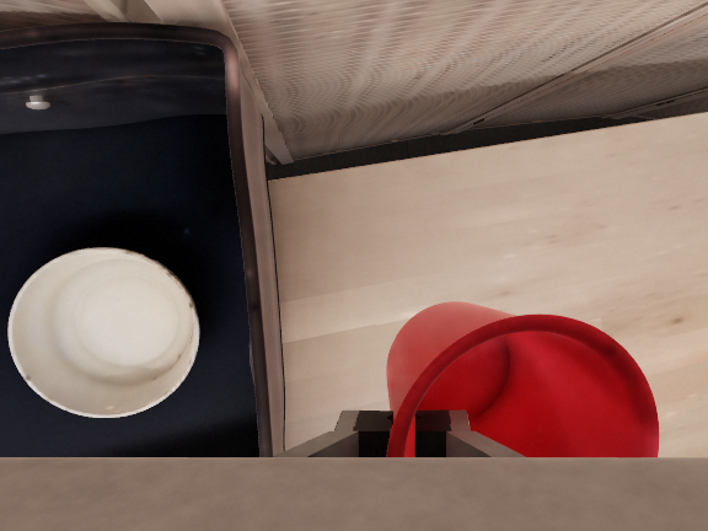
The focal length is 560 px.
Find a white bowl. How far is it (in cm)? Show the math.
Pixel: (108, 341)
Opposite edges: (103, 247), (103, 417)
Apparent size = 417 - 247 = 170 px
True size ≈ 11.1 cm
Distance from the camera = focal length · true size / apparent size = 560 · 11.1 / 170 = 36.6 cm
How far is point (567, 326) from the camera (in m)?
0.143
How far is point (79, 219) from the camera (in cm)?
38.9
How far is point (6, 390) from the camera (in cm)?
39.3
